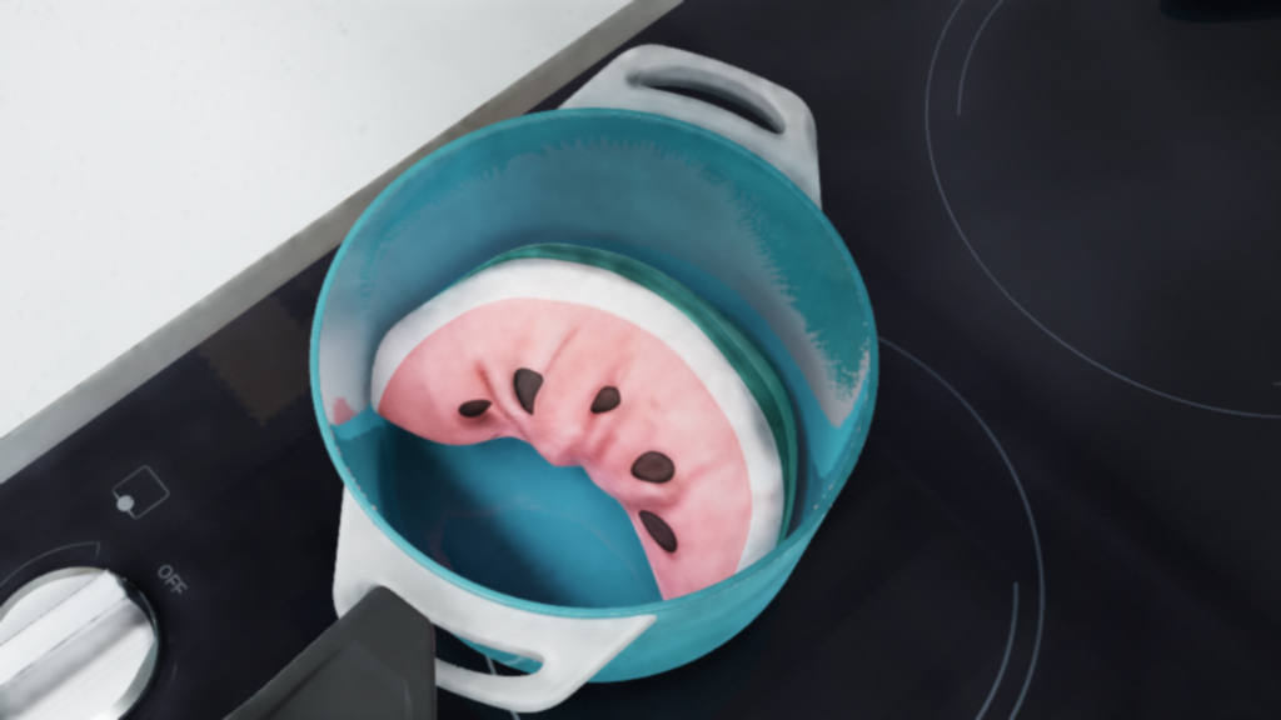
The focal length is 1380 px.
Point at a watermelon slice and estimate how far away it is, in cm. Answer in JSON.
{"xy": [557, 386], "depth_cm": 31.3}
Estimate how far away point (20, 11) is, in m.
0.412
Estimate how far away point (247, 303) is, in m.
0.368
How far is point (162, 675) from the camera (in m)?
0.326
